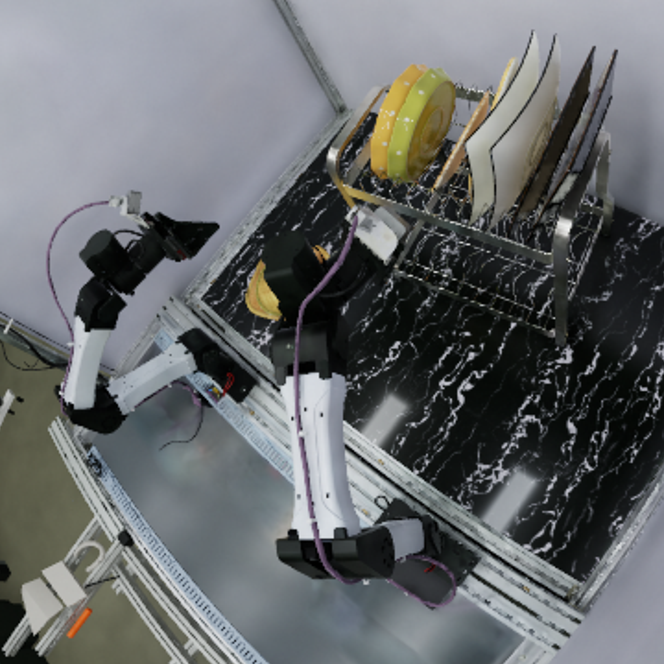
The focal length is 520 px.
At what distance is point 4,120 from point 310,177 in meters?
0.799

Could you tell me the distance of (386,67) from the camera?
112.1 centimetres

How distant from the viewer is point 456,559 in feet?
2.842

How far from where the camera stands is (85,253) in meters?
0.811

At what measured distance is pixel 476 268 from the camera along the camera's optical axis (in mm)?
1070

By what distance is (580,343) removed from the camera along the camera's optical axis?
926 millimetres

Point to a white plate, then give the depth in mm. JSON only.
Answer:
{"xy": [513, 152], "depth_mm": 533}

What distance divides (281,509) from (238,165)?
873 mm

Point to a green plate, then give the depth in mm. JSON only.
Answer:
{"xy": [436, 96], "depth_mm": 690}

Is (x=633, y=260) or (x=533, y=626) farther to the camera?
(x=633, y=260)

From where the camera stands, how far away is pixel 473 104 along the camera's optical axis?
40.53 inches

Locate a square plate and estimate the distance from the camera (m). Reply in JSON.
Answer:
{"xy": [585, 146], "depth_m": 0.498}

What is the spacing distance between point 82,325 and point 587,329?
3.105 feet

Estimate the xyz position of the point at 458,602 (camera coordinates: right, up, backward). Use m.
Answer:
(0.216, -0.507, -0.855)

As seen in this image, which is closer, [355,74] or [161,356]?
[161,356]

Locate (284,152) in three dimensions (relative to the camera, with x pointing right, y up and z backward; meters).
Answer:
(-0.139, 0.508, -1.410)

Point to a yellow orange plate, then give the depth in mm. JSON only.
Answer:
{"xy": [388, 124], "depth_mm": 689}

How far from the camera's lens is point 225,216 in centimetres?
139.1

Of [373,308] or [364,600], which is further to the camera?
[373,308]

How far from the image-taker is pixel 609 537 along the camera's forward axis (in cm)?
78.6

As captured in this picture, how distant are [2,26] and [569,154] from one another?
40.77 inches
